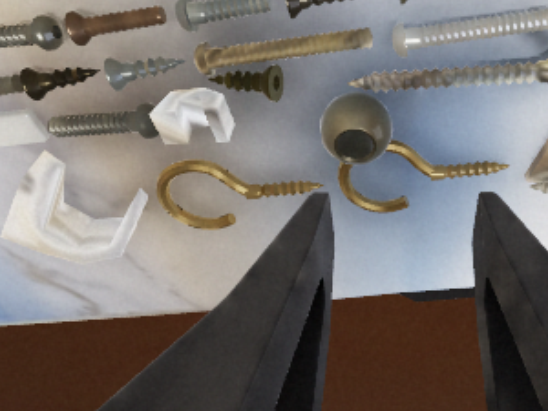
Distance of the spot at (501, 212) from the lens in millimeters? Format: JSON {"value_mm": 77}
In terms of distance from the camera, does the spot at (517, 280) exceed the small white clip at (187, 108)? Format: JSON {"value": false}
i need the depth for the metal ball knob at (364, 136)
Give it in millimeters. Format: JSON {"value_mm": 129}
